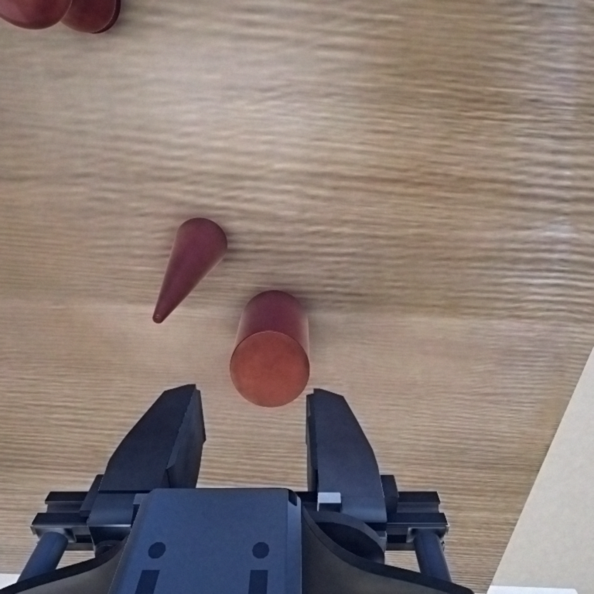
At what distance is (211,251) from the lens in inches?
7.59

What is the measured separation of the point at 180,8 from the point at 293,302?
0.131 metres

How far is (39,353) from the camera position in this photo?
0.795ft

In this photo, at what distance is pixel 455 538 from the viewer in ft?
1.017

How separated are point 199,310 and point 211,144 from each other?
0.083 m

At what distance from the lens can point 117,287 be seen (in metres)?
0.224

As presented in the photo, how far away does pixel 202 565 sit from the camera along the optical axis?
2.67 inches

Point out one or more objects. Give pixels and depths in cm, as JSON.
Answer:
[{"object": "red cylinder", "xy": [264, 360], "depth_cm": 19.5}, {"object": "maroon cone", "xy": [203, 237], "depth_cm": 19.3}]

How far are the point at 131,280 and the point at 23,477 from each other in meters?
0.166

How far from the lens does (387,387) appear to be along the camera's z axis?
25.2cm

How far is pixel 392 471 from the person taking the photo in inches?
11.06

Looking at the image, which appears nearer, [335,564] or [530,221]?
[335,564]

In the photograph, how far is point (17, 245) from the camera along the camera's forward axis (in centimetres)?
21.4

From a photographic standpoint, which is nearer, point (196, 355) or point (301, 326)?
point (301, 326)

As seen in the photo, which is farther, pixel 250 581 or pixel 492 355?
pixel 492 355

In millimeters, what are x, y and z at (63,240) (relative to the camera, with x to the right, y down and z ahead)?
(-111, -27, 213)

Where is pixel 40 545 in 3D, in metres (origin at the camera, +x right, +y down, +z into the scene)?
(-0.060, 0.058, 0.105)
